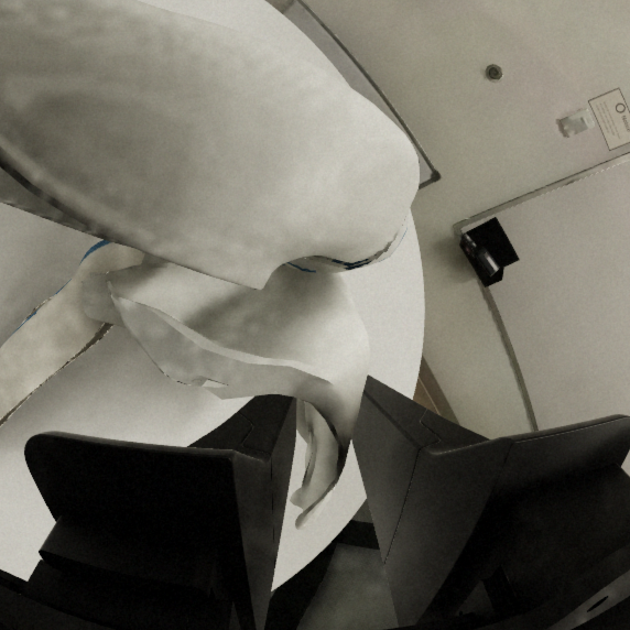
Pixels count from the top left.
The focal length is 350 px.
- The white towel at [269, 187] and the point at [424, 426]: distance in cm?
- about 5.5cm
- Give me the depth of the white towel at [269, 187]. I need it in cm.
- about 3.0cm
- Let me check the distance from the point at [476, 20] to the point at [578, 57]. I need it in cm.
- about 35.6cm
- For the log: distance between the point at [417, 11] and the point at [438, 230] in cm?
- about 84.3cm
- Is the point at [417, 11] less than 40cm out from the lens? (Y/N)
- N
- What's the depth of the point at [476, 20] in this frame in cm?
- about 79.1cm
